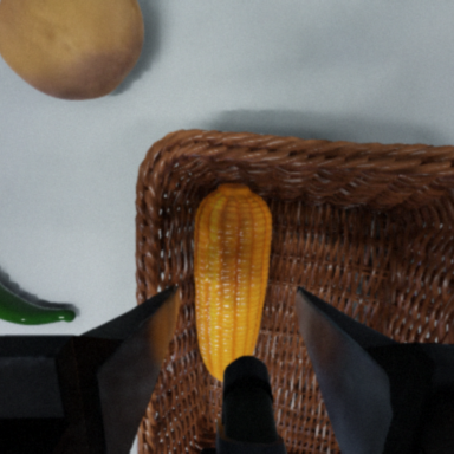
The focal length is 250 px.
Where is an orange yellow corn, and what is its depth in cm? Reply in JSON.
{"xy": [232, 232], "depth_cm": 13.5}
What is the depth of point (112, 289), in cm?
23.2
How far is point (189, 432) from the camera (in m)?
0.21
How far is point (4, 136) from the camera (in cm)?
22.2
